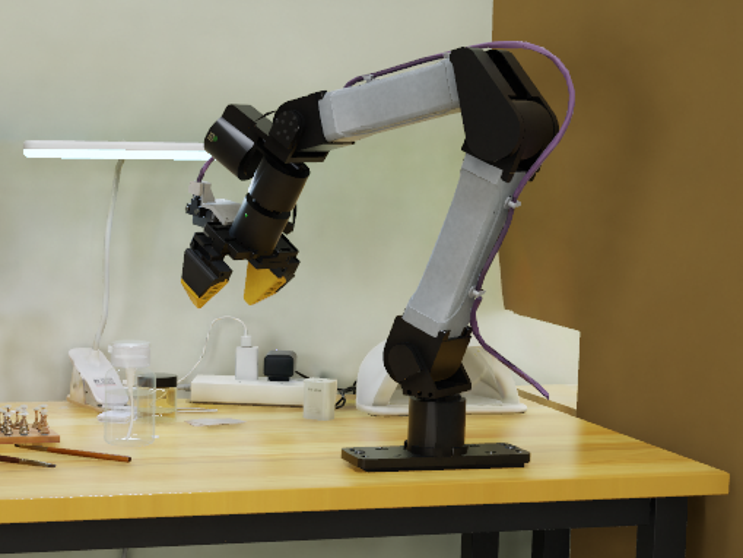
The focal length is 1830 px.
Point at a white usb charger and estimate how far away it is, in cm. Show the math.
Location: (245, 348)
Edges: (246, 330), (246, 379)
Span in the image = 379 − 330 = 49 px
Real span ≈ 6.5 cm
Depth = focal length × real span / span in the image = 1830 × 6.5 / 49 = 242.8 cm
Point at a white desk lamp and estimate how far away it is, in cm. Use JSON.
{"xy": [85, 368], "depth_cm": 234.8}
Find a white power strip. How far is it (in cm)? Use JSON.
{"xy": [224, 390], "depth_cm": 237.9}
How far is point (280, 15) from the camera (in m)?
2.428
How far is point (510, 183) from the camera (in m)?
1.897
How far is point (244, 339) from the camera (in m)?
2.407
